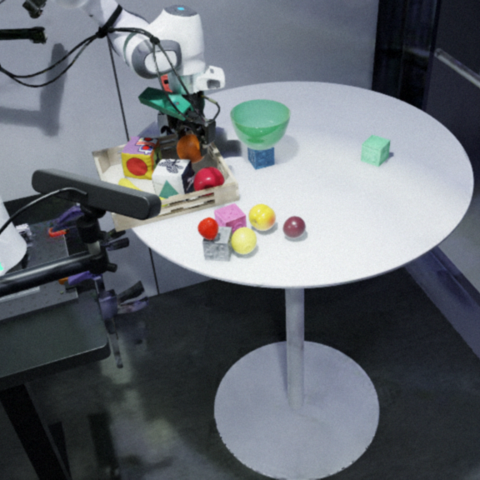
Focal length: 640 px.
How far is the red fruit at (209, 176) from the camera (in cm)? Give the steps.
Physical span ≈ 6.7 cm
Edge pixels: (194, 180), (221, 174)
Apparent span = √((221 - 194)² + (180 - 174)²) = 28 px
Depth = focal length × physical span / apparent span = 640 × 6.7 / 28 = 153.1 cm
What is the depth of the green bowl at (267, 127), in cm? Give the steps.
Physical span ≈ 13.6 cm
Edge pixels: (232, 124), (288, 124)
Apparent span = 288 - 232 = 56 px
Depth = focal length × physical span / apparent span = 640 × 13.6 / 56 = 155.4 cm
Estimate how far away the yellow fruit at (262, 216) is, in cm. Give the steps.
Physical span ≈ 6.4 cm
Edge pixels: (250, 209), (273, 224)
Apparent span = √((273 - 250)² + (224 - 209)²) = 27 px
Depth = focal length × physical span / apparent span = 640 × 6.4 / 27 = 151.7 cm
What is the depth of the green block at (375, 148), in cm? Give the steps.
Physical span ≈ 7.5 cm
Edge pixels: (371, 164), (379, 136)
Apparent span = √((379 - 371)² + (164 - 136)²) = 29 px
Depth = focal length × physical span / apparent span = 640 × 7.5 / 29 = 165.5 cm
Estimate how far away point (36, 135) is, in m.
2.158
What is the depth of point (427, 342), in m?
2.565
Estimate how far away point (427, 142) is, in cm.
172.4
